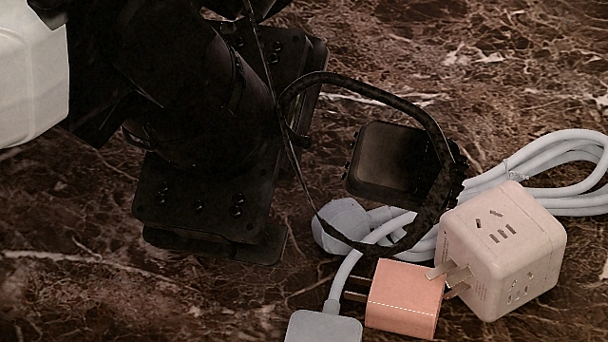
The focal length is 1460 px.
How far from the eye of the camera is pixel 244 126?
25.13 inches

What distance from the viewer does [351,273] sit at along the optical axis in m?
0.92

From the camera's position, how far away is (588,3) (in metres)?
1.10

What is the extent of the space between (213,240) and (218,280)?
9.29 inches

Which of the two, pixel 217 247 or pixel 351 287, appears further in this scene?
pixel 351 287

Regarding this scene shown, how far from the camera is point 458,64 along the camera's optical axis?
1051mm

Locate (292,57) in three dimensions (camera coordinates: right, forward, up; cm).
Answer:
(-0.6, 67.9, 5.3)

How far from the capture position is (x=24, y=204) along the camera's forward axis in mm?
954

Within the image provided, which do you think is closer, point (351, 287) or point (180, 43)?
point (180, 43)

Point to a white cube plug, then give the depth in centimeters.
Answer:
(495, 235), 86.7 centimeters

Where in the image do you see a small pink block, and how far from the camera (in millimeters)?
(413, 300), 871 millimeters

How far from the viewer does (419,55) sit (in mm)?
1056

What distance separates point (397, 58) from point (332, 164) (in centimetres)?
11.5

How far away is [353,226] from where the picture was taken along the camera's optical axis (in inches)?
35.91

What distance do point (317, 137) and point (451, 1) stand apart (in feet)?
0.57

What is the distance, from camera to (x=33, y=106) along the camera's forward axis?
0.50m

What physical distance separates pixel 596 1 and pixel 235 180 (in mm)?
516

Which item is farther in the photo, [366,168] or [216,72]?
[366,168]

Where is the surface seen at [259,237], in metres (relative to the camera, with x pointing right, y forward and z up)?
(-0.020, 0.663, -0.030)
